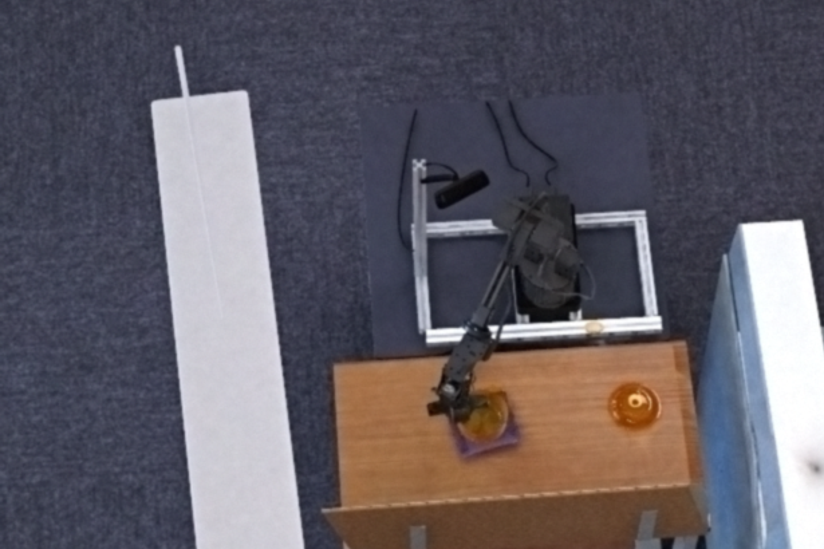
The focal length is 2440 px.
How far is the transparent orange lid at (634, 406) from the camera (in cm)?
409.7
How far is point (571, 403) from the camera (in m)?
4.081
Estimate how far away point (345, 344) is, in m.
4.913
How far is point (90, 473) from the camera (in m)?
4.771
